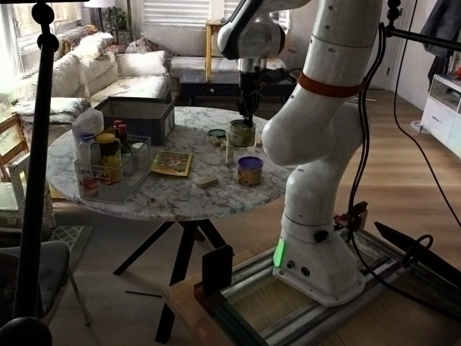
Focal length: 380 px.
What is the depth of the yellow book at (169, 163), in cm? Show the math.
Physical size ≈ 13.2 cm
Endpoints: (153, 162), (189, 165)
Size in the image = √((189 − 153)² + (165 − 162)²) = 36 px
Depth = focal length × physical size ÷ size in the image = 380 × 13.2 ÷ 36 = 139.3 cm
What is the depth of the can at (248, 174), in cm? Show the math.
Physical size ≈ 8.3 cm
Endpoints: (237, 174), (261, 176)
Size in the image = √((261 − 237)² + (176 − 174)²) = 24 px
Depth = focal length × physical size ÷ size in the image = 380 × 8.3 ÷ 24 = 131.4 cm
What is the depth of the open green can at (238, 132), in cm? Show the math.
Physical size ≈ 8.2 cm
Endpoints: (229, 132), (255, 133)
Size in the image = √((255 − 229)² + (133 − 132)²) = 26 px
Depth = focal length × physical size ÷ size in the image = 380 × 8.2 ÷ 26 = 119.8 cm
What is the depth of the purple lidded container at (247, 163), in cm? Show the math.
Physical size ≈ 8.8 cm
Endpoints: (237, 163), (263, 163)
Size in the image = 263 − 237 = 26 px
Depth = focal length × physical size ÷ size in the image = 380 × 8.8 ÷ 26 = 128.6 cm
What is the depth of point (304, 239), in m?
0.836
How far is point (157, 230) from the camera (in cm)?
171.8
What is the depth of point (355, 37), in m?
0.631
